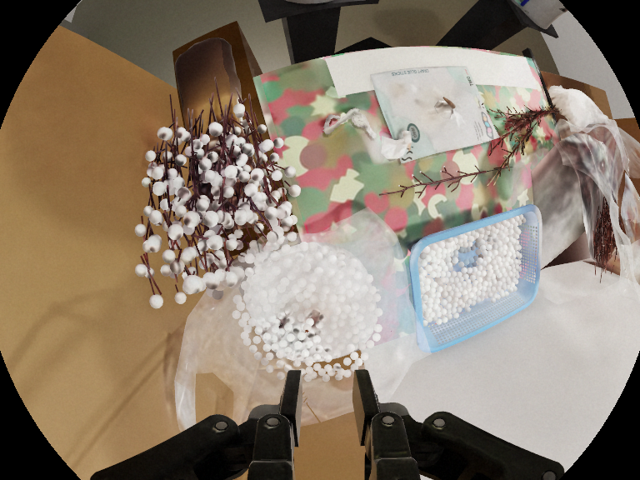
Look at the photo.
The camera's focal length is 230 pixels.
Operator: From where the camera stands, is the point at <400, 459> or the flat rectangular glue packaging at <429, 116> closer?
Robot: The point at <400, 459>
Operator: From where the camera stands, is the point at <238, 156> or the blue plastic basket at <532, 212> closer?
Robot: The point at <238, 156>
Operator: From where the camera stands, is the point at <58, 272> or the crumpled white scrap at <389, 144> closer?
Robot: The point at <58, 272>
